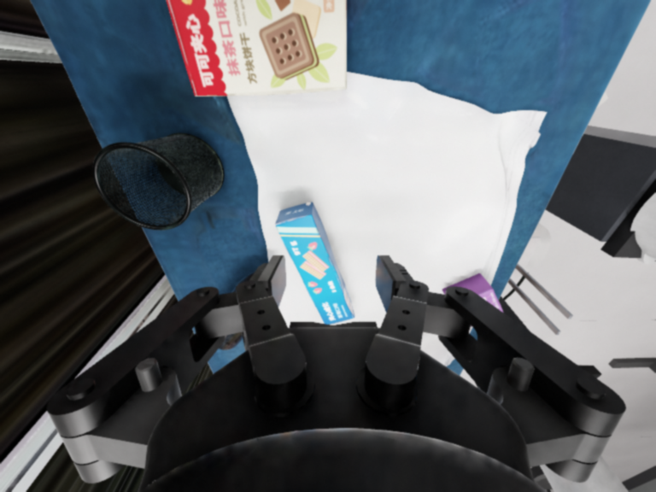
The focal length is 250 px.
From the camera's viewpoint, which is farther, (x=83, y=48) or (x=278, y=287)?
(x=83, y=48)

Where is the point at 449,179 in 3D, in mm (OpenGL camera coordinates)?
(160, 87, -324)

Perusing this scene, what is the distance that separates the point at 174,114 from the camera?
0.956 feet

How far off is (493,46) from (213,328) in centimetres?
36.5

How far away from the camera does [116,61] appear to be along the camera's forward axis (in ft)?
0.865

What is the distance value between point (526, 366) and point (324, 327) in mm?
59

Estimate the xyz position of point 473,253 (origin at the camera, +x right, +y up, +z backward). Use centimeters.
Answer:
(23.2, -1.2, -39.2)

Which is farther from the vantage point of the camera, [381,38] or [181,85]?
[181,85]

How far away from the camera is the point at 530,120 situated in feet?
0.974

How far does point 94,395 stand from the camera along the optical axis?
59 millimetres

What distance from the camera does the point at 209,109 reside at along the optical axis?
0.289m

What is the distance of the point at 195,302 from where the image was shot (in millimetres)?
98

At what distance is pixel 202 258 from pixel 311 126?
0.272 meters

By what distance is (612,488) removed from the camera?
16.93 inches

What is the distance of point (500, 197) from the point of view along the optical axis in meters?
0.339

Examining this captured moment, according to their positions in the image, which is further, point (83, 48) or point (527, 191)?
point (527, 191)

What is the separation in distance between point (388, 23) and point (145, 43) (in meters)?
0.250
